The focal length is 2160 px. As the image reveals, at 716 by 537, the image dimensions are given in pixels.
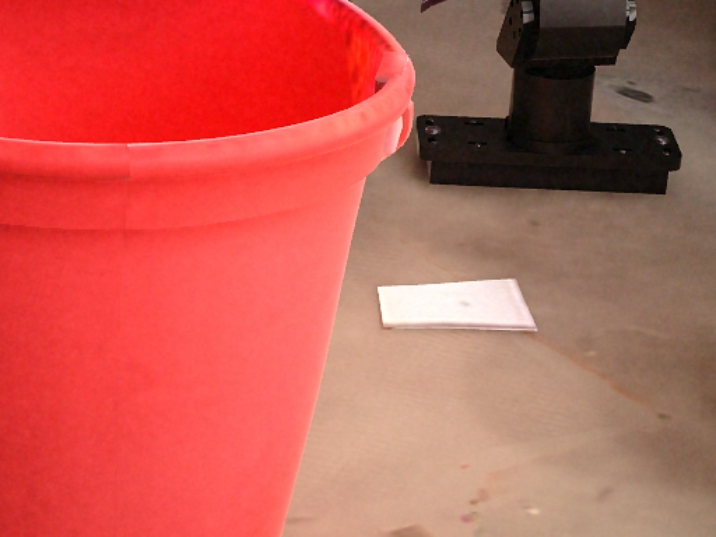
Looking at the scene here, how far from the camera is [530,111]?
161.5cm

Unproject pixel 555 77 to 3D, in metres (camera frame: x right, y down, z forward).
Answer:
(0.147, -0.142, 1.602)

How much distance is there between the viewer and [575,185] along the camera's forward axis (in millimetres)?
1634

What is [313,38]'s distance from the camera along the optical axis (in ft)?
3.69

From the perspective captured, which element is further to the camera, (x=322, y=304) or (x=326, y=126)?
(x=322, y=304)

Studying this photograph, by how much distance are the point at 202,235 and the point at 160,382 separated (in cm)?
8.3

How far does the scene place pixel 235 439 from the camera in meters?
1.04

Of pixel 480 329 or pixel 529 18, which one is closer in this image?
pixel 480 329

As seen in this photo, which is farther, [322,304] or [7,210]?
[322,304]

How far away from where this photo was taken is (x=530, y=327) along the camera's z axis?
1.41 m

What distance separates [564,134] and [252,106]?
50.4 cm

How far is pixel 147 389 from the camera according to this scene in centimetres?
98.8

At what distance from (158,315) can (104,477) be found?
98mm

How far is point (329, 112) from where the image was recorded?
1.12 metres

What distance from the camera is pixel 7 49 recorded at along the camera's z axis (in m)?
1.17

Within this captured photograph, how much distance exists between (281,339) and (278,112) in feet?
0.58

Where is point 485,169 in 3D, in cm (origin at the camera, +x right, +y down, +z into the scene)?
(9.7, -7.4, 162.7)
